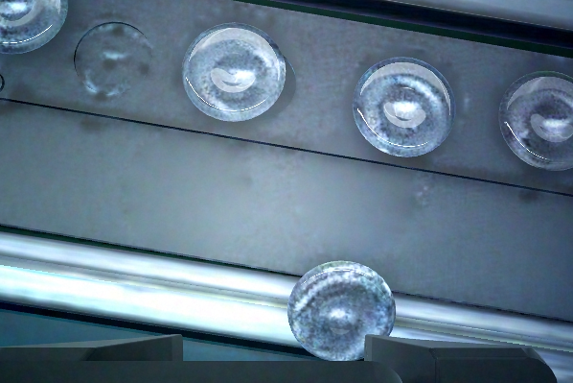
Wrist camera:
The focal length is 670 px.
| wrist-cam end effector alignment to the surface at x=469, y=140 (mm) | right by 71, up by 52 |
| the clear lens at x=327, y=309 horizontal side vs hand | right |
| Vertical direction from the gripper axis to the surface at x=300, y=252 in wrist view | up |
| the surface at x=300, y=252 L-R distance from jaws (mm) | right by 8 |
| the clear lens at x=327, y=309 along-axis offset from the fingertips (mm) | 48 |
| lens-to-surface at x=300, y=252 distance (mm) | 240 |
